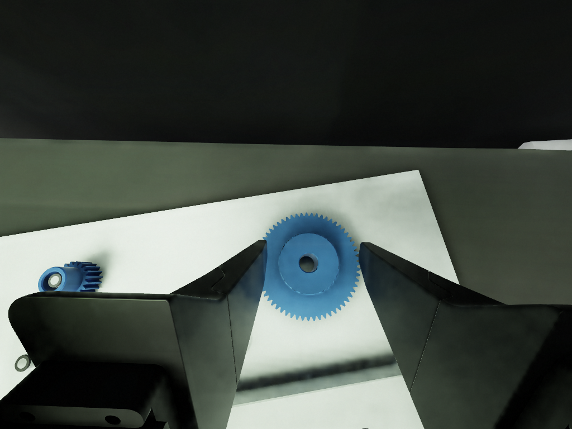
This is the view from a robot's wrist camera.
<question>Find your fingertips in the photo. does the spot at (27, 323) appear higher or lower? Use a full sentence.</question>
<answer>In the photo, the spot at (27, 323) appears lower than the fingertips.</answer>
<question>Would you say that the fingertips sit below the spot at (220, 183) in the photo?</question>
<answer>Yep.</answer>
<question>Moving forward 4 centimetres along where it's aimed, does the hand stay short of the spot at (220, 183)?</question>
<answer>Yep</answer>
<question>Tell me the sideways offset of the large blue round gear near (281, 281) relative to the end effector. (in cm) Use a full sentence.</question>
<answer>Relative to the jaws, the side-to-side position of the large blue round gear near (281, 281) is 1.6 centimetres to the left.</answer>
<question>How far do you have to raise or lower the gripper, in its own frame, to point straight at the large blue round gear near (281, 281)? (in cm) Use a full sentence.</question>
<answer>For the arm to point straight at the large blue round gear near (281, 281), its up/down shift in the gripper's own frame is 2.5 centimetres down.</answer>
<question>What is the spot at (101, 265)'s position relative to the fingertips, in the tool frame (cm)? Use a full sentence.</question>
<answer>Reaching the spot at (101, 265) means the fingers travel 13.3 centimetres to the left, 2.5 centimetres down and 2.0 centimetres forward.</answer>
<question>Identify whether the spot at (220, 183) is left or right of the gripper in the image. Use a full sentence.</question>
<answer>To bring the tool in line with the spot at (220, 183), nudge it left.</answer>
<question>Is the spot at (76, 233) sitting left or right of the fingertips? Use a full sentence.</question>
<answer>The spot at (76, 233) is positioned to the gripper's left.</answer>
